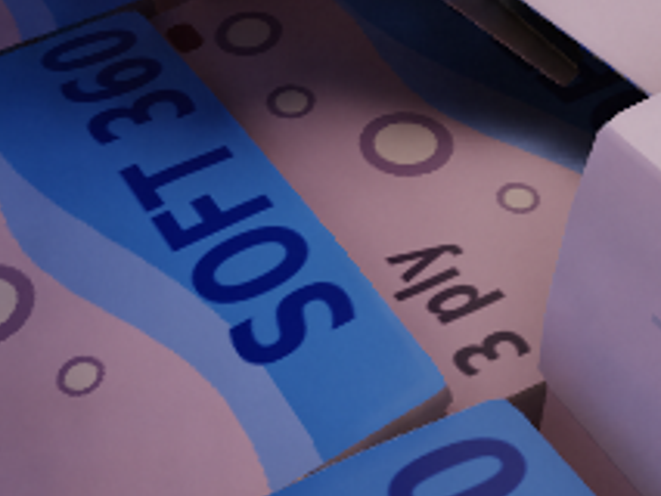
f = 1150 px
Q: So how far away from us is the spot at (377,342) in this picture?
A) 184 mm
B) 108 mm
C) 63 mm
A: A
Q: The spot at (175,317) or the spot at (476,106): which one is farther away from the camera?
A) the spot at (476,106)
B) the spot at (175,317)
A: A
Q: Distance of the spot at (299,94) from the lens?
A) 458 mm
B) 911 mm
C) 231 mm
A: C
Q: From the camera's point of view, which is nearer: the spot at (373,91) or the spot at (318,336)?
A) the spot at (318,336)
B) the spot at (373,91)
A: A
